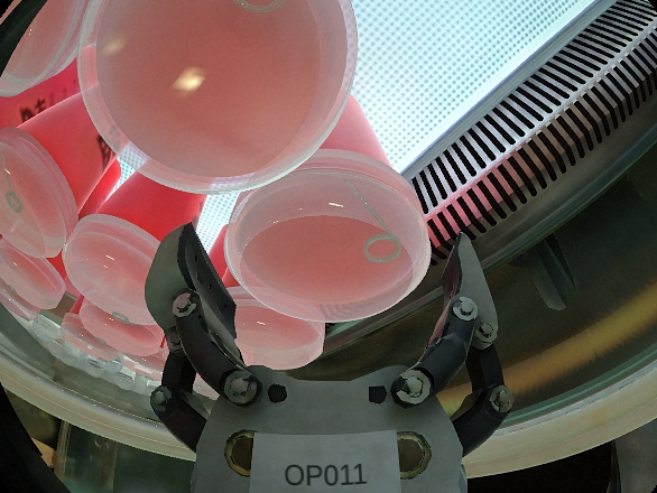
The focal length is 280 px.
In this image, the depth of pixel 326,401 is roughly 0.063 metres.
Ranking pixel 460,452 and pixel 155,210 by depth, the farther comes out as pixel 155,210.
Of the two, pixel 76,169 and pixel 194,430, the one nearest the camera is pixel 194,430.
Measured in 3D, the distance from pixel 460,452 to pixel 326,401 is 0.038 metres.
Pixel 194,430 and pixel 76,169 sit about 0.159 metres from each other.
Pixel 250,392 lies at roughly 0.060 metres from the camera.
